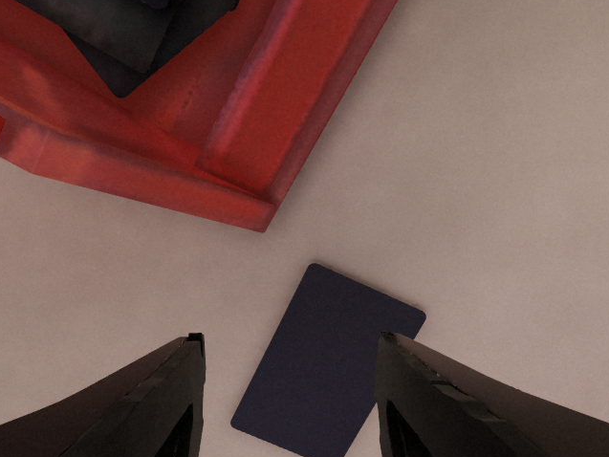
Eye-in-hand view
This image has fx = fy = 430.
[request] From the camera, how far is the dark navy card at (315, 347)?
[reply] 18.4 cm
[request] Give the depth of point (233, 415) relative to the camera.
[reply] 19.2 cm
[request] Is point (505, 402) farther from the camera than point (232, 207), or is it the other way around?
[reply] point (232, 207)
[request] whats closer to the camera point (362, 96) or point (160, 349)
[reply] point (160, 349)
[request] How far back from the lens is point (101, 251)?
[reply] 17.5 cm
[request] Would point (410, 105) be more than 22 cm from the camera in this shot?
[reply] no
